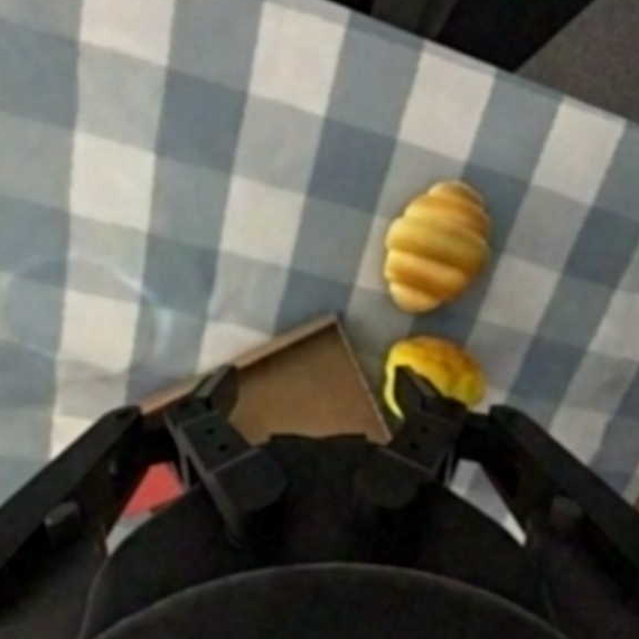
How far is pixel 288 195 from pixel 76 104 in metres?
0.15

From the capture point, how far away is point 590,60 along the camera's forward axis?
824mm

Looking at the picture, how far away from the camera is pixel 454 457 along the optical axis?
99 millimetres

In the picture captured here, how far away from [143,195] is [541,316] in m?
0.32

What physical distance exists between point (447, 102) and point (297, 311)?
0.599ft

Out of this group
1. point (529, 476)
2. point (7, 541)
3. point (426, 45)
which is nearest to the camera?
point (7, 541)

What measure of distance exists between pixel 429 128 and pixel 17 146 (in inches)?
11.12

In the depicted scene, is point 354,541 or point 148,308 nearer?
point 354,541

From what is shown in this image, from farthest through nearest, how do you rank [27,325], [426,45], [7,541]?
[27,325], [426,45], [7,541]

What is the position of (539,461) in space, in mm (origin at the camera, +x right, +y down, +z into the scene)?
(60, 38, 72)

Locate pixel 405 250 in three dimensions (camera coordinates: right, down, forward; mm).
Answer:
(55, -45, 170)

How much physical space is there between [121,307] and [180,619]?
0.23 m

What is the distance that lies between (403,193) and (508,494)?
186 millimetres

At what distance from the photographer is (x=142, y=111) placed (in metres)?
0.18

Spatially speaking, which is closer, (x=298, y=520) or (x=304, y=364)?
(x=298, y=520)

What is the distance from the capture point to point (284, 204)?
19.3 centimetres

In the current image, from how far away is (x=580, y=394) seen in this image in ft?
0.79

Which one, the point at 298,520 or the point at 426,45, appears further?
the point at 426,45

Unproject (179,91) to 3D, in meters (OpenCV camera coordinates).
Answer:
(-0.093, -0.153, 0.174)

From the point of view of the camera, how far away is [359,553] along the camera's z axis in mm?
50

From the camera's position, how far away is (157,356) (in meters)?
0.21

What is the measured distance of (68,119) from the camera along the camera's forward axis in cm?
17.5

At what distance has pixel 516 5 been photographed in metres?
0.32
